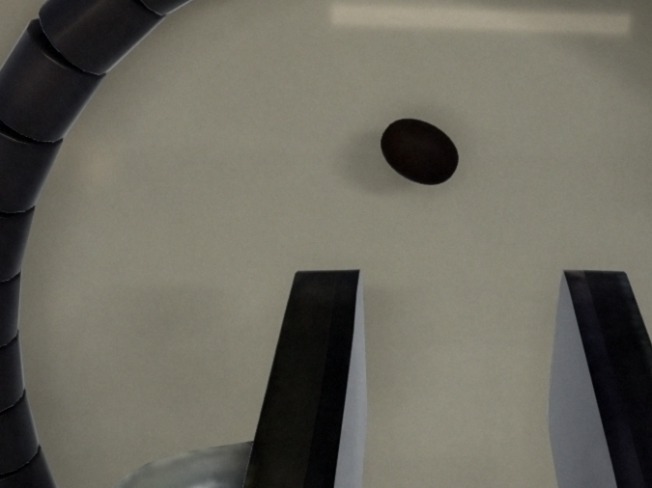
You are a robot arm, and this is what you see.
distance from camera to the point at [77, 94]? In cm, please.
11.5

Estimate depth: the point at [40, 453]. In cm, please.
15.2

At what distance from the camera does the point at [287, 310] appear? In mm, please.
93

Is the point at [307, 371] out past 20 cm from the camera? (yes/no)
No.

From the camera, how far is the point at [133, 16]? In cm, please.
10.9

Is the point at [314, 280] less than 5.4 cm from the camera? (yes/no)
No.

